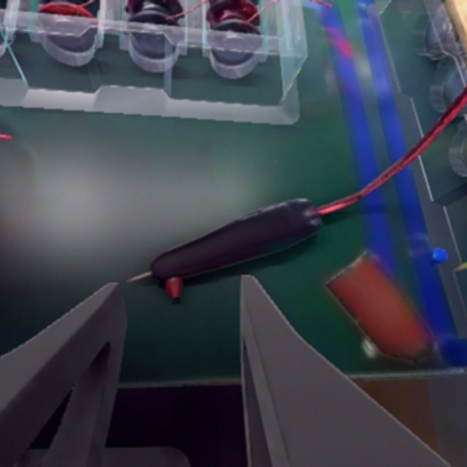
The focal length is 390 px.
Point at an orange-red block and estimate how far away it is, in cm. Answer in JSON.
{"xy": [387, 306], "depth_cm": 25.3}
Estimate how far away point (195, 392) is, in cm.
90.8
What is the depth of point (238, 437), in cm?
89.1
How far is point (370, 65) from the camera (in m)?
0.322
